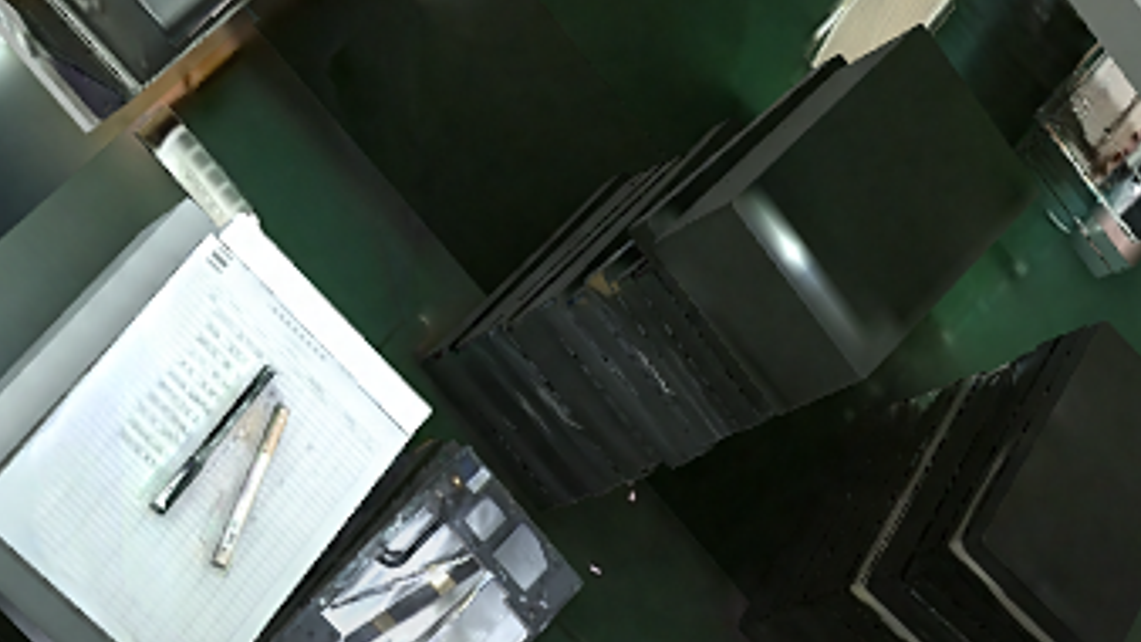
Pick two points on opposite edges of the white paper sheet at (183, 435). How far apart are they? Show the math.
Actual span ≈ 20.8 cm
Endpoints: (98, 361), (320, 555)
Span in the image = sqrt((320 - 98)^2 + (555 - 361)^2) = 295 px
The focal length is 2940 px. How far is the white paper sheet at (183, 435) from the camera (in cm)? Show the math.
Depth = focal length * actual span / span in the image = 2940 * 20.8 / 295 = 207.3 cm
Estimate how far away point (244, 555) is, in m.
2.104
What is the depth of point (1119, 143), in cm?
281.9
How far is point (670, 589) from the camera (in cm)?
247.7
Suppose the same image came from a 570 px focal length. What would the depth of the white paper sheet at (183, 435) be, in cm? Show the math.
Depth = focal length * actual span / span in the image = 570 * 20.8 / 295 = 40.2 cm
